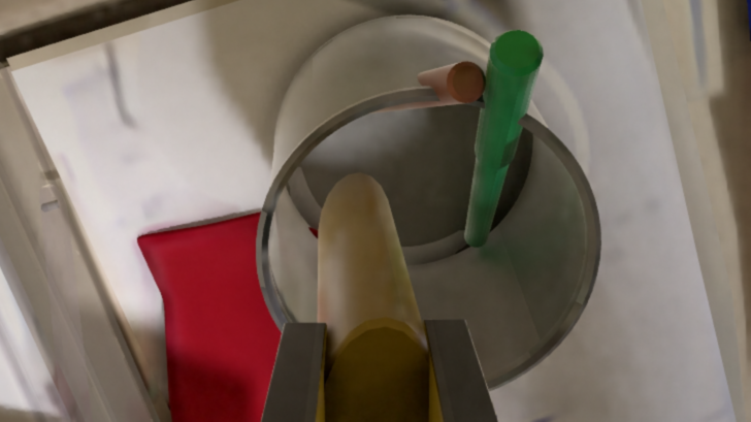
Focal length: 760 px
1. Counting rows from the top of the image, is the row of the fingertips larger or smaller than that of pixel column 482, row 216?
The row number is larger for the fingertips.
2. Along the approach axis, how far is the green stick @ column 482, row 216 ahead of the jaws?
The green stick @ column 482, row 216: 11.8 cm.
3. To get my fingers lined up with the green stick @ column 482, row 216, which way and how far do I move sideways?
Around 3.7 cm right.
